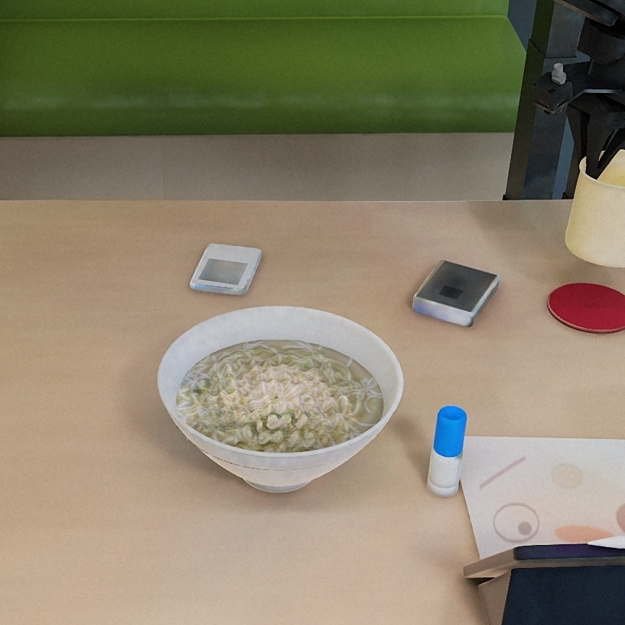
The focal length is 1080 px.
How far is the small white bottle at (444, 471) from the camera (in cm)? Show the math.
Real size ≈ 2.6 cm
Endpoints: (429, 469), (459, 473)
Apparent size = sqrt((459 - 429)^2 + (473 - 469)^2) = 30 px
Distance from the camera = focal length * real size / apparent size = 1080 * 2.6 / 30 = 93.6 cm
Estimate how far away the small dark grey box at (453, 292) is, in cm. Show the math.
Real size ≈ 7.4 cm
Endpoints: (422, 284), (488, 302)
Apparent size = sqrt((488 - 422)^2 + (302 - 284)^2) = 68 px
Distance from the camera = focal length * real size / apparent size = 1080 * 7.4 / 68 = 117.5 cm
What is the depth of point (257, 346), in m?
0.985
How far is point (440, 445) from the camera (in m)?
0.907
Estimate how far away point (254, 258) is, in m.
1.237
